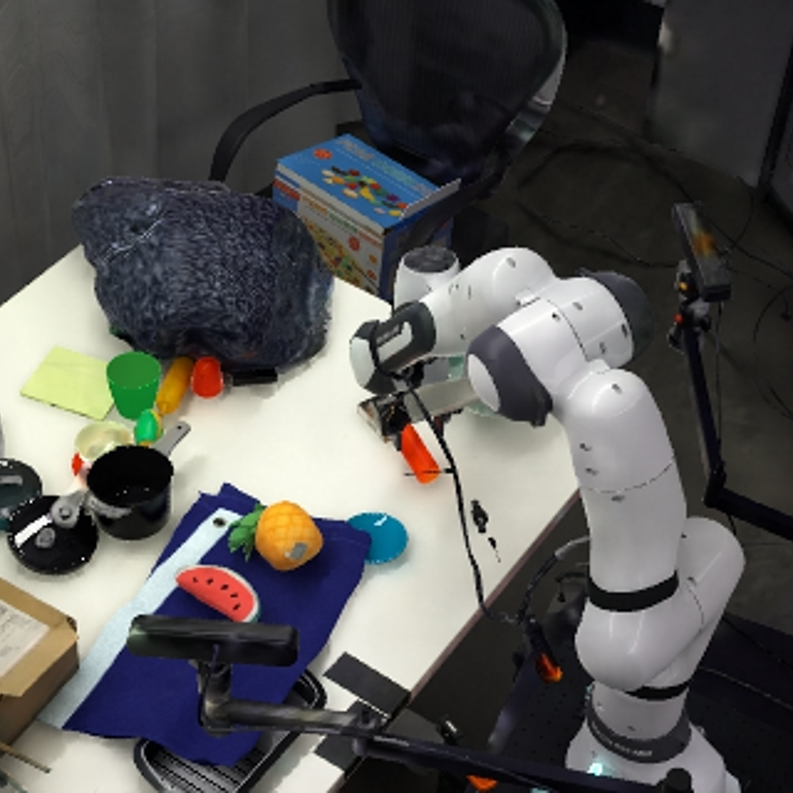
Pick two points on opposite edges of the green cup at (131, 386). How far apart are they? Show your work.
True span ≈ 6.9 cm
Opposite edges: (109, 386), (157, 386)
Span in the image = 157 - 109 = 48 px
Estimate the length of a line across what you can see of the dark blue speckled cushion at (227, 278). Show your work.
True span ≈ 37.1 cm
Opposite edges: (96, 271), (334, 284)
Span in the image = sqrt((334 - 96)^2 + (284 - 271)^2) = 238 px
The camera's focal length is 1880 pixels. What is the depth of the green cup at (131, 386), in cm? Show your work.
Distance = focal length * true span / span in the image = 1880 * 6.9 / 48 = 270.2 cm
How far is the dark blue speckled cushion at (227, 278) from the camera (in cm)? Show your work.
Distance = focal length * true span / span in the image = 1880 * 37.1 / 238 = 293.1 cm
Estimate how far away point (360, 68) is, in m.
3.685
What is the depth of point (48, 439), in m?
2.710
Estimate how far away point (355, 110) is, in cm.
450.7
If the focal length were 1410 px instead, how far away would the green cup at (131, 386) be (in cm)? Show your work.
Distance = focal length * true span / span in the image = 1410 * 6.9 / 48 = 202.7 cm
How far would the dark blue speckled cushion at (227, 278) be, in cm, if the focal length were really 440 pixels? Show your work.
Distance = focal length * true span / span in the image = 440 * 37.1 / 238 = 68.6 cm
